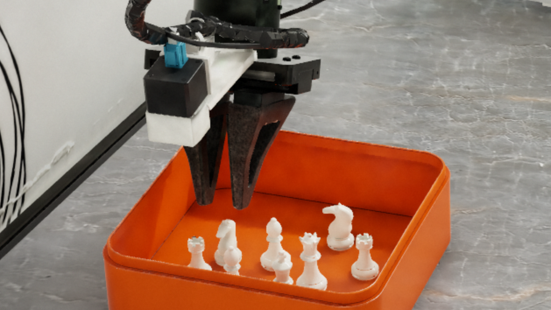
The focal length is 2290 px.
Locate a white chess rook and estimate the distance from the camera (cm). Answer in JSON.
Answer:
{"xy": [358, 270], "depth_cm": 150.2}

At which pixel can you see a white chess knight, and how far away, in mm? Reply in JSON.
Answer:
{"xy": [335, 228], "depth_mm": 1531}

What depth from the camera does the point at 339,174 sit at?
1571 mm

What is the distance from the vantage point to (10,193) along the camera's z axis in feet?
5.52

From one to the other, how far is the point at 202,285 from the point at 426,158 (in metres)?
0.20

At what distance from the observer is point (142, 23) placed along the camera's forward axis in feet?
4.42

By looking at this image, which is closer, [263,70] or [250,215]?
[263,70]

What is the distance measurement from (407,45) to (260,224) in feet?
0.94

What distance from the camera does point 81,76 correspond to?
1.74m

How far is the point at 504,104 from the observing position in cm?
170.5

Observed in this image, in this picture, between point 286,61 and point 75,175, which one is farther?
point 75,175

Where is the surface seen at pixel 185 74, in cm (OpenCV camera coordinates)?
(-5.5, -4.9, 139.2)

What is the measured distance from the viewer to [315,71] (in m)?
1.50

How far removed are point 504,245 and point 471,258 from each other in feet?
0.09

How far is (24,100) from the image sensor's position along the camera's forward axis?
1.67 metres

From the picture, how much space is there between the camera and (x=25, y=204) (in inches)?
67.09

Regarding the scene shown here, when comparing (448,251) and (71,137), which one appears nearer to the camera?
(448,251)

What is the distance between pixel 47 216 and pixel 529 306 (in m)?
0.35

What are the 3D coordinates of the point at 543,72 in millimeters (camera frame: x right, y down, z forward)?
(204, -63, 1745)
